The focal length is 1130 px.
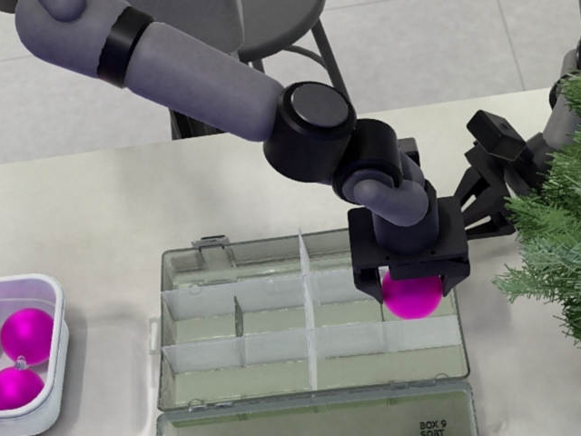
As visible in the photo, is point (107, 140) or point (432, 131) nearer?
point (432, 131)

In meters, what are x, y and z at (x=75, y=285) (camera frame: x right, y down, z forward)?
(-0.231, 0.073, 1.216)

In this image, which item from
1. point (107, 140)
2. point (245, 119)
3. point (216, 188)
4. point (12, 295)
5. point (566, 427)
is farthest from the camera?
point (107, 140)

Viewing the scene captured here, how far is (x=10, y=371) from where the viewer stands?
1.09 metres

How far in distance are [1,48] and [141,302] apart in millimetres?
1609

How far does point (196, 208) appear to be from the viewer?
4.136 ft

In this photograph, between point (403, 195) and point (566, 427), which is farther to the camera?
point (566, 427)

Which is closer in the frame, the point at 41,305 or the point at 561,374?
the point at 561,374

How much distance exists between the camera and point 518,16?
2.47 meters

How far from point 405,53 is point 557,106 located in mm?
1370

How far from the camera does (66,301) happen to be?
120.4 cm

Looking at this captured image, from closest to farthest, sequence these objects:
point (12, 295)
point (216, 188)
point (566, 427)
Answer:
point (566, 427)
point (12, 295)
point (216, 188)

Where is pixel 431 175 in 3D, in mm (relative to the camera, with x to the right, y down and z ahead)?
(156, -47, 1244)

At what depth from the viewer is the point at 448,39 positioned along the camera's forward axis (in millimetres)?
2453

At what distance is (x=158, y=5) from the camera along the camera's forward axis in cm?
124.3

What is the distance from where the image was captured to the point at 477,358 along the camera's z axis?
1.09m

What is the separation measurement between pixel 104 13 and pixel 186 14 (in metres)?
0.39

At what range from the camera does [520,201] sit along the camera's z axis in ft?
2.90

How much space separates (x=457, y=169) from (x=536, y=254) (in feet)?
1.46

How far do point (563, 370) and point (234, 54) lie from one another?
0.69 meters

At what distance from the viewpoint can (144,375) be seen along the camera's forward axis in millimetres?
1133

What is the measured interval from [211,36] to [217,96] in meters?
0.42

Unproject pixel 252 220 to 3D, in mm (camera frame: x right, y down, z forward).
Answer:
(-41, 2, 1239)
